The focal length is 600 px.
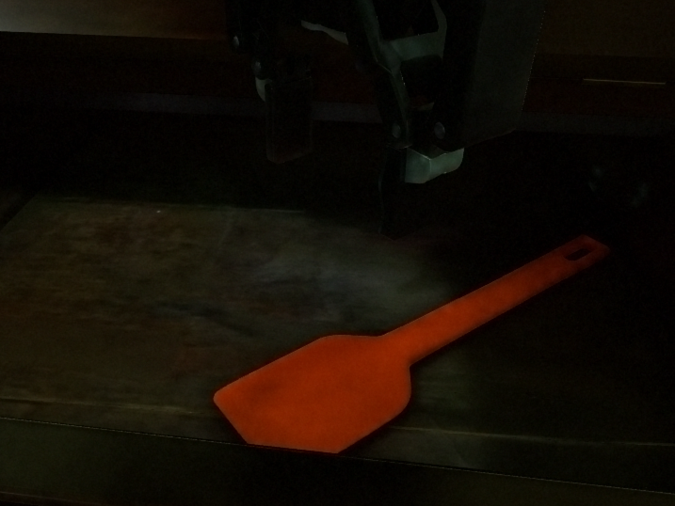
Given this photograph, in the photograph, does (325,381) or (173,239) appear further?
(173,239)

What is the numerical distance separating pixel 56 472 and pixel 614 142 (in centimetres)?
38.7

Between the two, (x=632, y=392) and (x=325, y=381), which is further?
(x=632, y=392)

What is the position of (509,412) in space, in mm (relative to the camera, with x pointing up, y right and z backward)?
(-73, 78, -281)

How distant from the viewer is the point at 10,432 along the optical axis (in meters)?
0.15

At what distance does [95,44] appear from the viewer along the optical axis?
311mm

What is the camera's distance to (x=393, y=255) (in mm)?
378

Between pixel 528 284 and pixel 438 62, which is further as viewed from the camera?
pixel 528 284

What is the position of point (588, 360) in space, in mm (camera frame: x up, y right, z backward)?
(-54, 125, -311)

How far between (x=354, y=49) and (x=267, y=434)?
6.19 inches

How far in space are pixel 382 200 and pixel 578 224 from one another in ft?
0.82

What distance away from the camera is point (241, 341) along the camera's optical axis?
307 millimetres

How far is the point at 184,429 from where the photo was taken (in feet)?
0.85

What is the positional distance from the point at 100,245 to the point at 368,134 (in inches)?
10.17

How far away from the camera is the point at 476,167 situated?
48.2 centimetres

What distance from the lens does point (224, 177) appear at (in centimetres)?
45.2

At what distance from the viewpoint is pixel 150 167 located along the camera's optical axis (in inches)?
18.08
